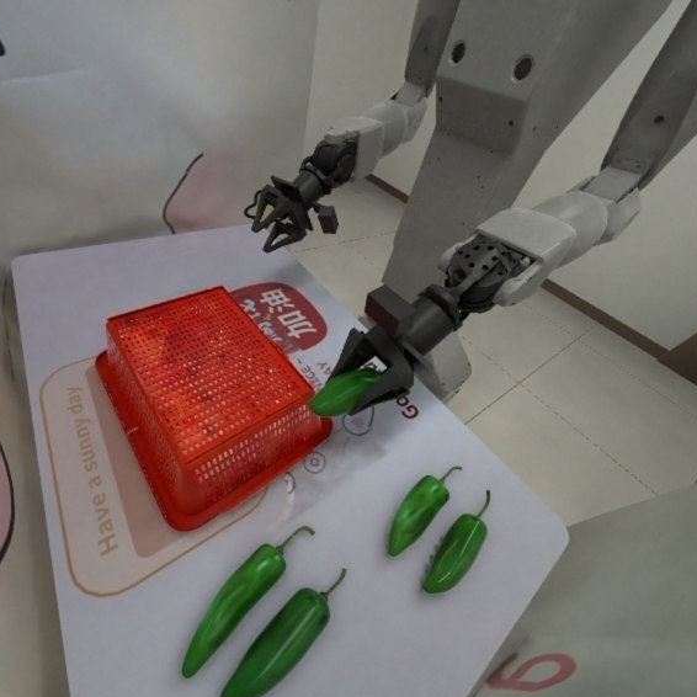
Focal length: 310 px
**Question:** Looking at the red plastic basket seen at 192,500, how wide is it (metres)?
**Answer:** 0.257

**Question:** Tell me how far into the scene the green pepper seen at 456,542 sits, measured from the camera. Report lengths in metres.
**Answer:** 0.382

**Question:** Camera distance of the red plastic basket seen at 192,500 (metres)?
**Answer:** 0.367

